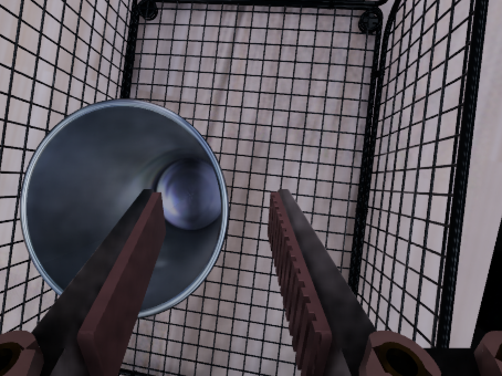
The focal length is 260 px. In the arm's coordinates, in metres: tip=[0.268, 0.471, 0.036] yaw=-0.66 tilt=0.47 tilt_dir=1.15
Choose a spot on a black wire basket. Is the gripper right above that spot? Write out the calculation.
Black wire basket: at (367, 24)
Spot straight below the gripper: (223, 207)
Error right in the picture ≈ 0.100 m
Error up in the picture ≈ 0.132 m
Picture right, in the arm's axes = (cos(yaw), sin(yaw)) = (cos(-0.66), sin(-0.66)) = (0.790, -0.613)
Picture up, in the arm's axes = (-sin(yaw), cos(yaw)) = (0.613, 0.790)
Move = error right × picture right + error up × picture up = 0.100 × (0.790, -0.613) + 0.132 × (0.613, 0.790) = (0.160, 0.043) m
Goal = tip + move = (0.268, 0.471) + (0.160, 0.043) = (0.428, 0.514) m
Distance to move = √(0.160² + 0.043²) = 0.166 m
Lined up (within 0.02 m)? 0.166 ≥ 0.02, so no
